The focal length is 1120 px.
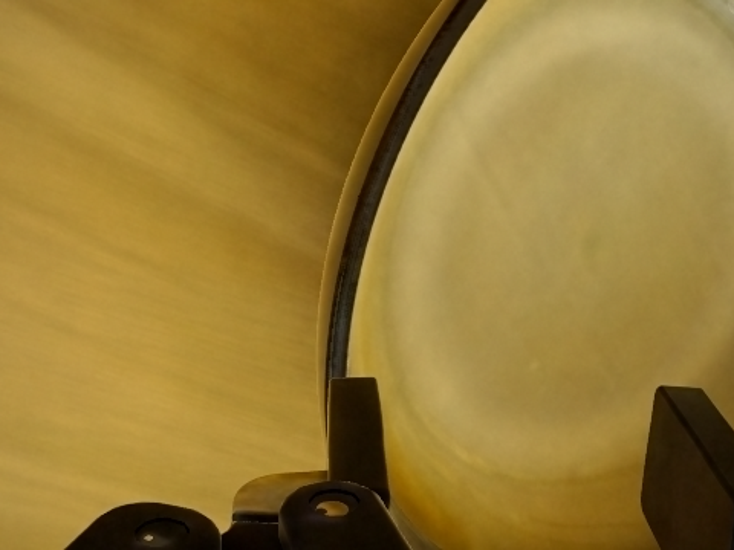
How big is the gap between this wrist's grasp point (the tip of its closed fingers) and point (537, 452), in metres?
0.124

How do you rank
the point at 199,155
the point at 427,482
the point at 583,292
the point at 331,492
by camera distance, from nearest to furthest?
the point at 331,492 → the point at 199,155 → the point at 427,482 → the point at 583,292

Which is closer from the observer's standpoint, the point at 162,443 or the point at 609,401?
the point at 162,443

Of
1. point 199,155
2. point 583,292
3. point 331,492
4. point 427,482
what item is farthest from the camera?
point 583,292

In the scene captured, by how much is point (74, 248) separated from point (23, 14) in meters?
0.048

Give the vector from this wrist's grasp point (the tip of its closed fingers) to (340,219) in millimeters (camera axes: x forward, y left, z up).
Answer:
(27, 27, 35)

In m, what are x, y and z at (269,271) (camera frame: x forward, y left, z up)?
(0.256, 0.022, 0.001)

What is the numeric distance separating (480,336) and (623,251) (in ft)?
0.155

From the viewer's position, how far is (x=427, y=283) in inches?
10.26

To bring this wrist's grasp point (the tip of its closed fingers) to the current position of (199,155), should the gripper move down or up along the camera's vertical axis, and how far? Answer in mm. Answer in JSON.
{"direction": "up", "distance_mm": 51}

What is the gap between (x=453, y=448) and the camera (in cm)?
27.6

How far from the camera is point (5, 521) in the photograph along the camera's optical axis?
0.793 feet

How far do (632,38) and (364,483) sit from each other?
17.1 centimetres

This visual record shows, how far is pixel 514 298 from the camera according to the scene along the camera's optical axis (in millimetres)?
277

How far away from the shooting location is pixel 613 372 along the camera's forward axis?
30.1 cm

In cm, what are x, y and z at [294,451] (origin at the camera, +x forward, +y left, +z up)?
(27.4, 1.8, -4.3)

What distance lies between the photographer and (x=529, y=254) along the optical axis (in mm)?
275

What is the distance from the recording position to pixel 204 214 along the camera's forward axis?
0.801 feet

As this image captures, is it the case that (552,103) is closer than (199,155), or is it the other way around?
(199,155)

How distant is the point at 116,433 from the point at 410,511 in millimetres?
68

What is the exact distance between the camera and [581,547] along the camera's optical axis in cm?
29.0

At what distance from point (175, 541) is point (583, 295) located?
0.624 feet

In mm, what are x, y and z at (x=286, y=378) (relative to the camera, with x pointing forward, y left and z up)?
(267, 19, -25)

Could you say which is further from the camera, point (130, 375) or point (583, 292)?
point (583, 292)

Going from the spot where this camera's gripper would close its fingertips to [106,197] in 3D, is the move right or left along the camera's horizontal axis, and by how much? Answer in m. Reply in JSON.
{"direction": "left", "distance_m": 0.076}

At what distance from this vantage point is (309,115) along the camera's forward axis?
25.0 cm

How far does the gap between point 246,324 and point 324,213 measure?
1.24 inches
